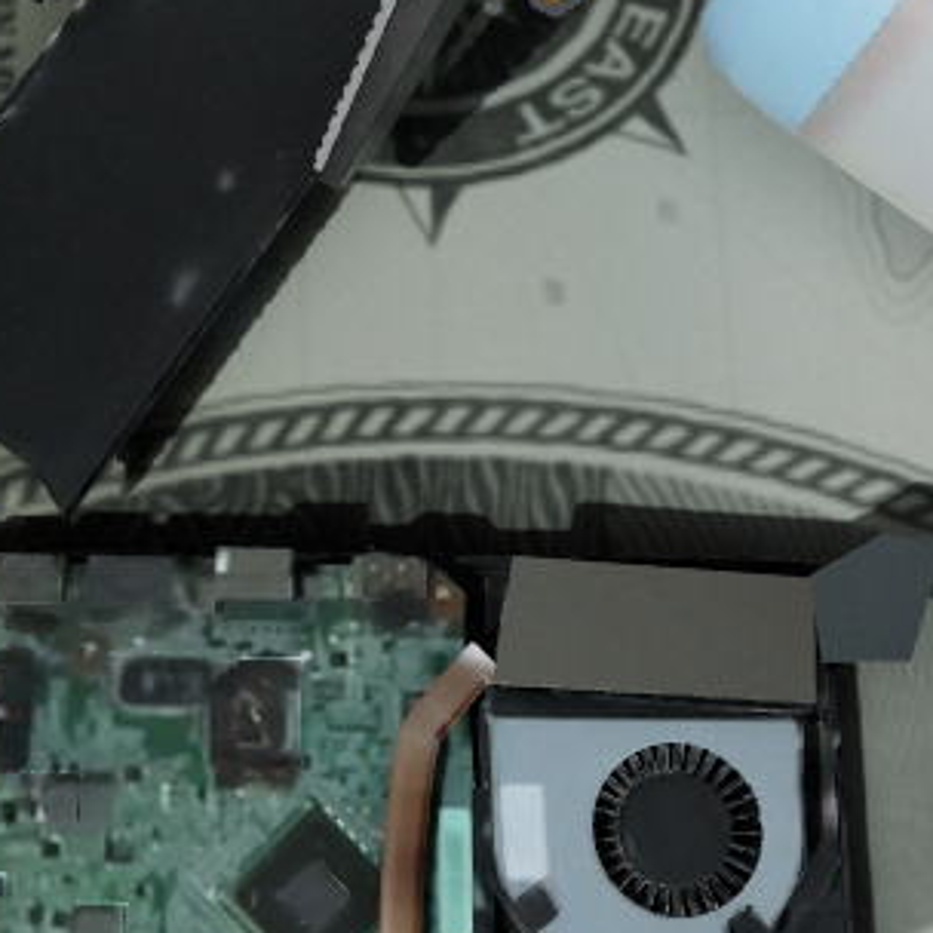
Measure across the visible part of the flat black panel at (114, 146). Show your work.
True span ≈ 6.9 cm
Endpoints: (21, 75), (260, 256)
Apparent span = √((260 - 21)² + (256 - 75)²) = 300 px
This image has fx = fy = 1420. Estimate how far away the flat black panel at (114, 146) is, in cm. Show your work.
Depth = focal length · true span / apparent span = 1420 · 6.9 / 300 = 32.7 cm
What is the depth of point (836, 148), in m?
0.310
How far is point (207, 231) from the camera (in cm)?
31.0
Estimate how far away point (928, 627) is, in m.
0.322
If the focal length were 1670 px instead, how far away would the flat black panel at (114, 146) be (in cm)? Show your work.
Depth = focal length · true span / apparent span = 1670 · 6.9 / 300 = 38.4 cm
